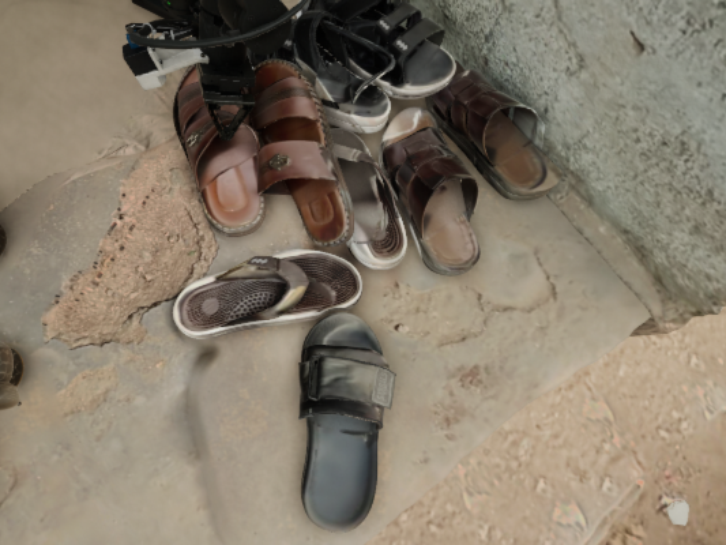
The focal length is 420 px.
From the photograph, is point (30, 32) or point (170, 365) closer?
point (170, 365)

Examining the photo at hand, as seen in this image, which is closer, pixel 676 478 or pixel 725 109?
pixel 725 109

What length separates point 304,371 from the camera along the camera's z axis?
55.1 centimetres

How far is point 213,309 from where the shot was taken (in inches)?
22.91

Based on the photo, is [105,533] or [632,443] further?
[632,443]

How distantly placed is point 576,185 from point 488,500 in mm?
642

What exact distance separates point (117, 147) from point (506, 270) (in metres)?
0.644

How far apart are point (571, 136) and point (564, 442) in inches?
24.88

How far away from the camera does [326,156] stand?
586 millimetres

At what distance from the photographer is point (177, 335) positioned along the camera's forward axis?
0.590m

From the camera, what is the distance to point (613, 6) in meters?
0.515

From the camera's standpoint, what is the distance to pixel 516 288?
0.679 metres

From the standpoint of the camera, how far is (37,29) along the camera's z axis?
683 millimetres

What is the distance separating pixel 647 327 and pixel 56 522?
0.910 meters

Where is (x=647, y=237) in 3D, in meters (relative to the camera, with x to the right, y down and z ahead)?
(0.433, -0.053, 0.661)

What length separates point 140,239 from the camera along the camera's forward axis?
636 mm

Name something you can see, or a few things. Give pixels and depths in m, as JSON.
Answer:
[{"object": "slide", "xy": [335, 443], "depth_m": 0.556}, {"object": "dark sandal", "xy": [455, 105], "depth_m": 0.676}, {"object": "brown white flip flop", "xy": [236, 309], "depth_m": 0.587}, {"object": "brown sandal", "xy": [301, 145], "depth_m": 0.577}]

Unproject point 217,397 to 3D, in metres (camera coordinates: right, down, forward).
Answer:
(-0.203, 0.172, 0.577)
